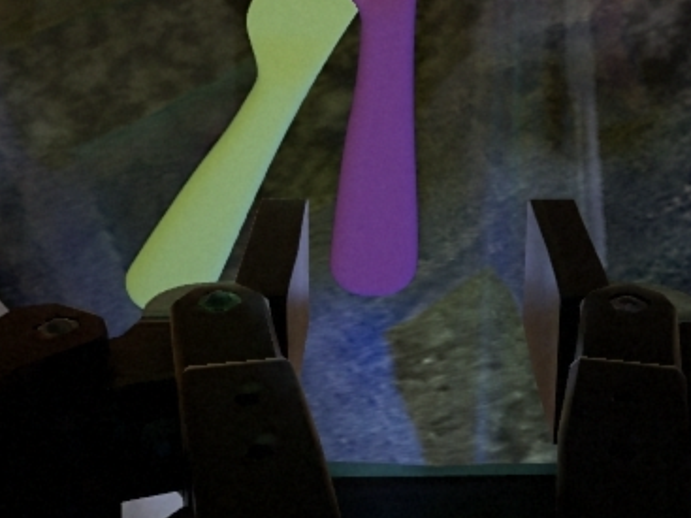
Distance of the yellow-green plastic knife at pixel <298, 40> relative to point <102, 517>? Measure in centimetres. Tell me briefly. Estimated: 15.6 cm.
Which has the lower depth value, point <91, 356> or the yellow-green plastic knife at pixel <298, 40>? Tell me briefly. The closer one is point <91, 356>.
Depth-wise, which is further back, point <102, 517> or point <460, 509>? Tell me briefly. My answer is point <102, 517>.
At what distance from the camera does point <121, 355> appear? Measure in centimetres. Tell me briefly. It's about 14.4 cm away.
Find the distance between point <460, 509> and point <96, 394>. Measure in centimetres. Tell me briefly. The distance is about 4.7 cm.
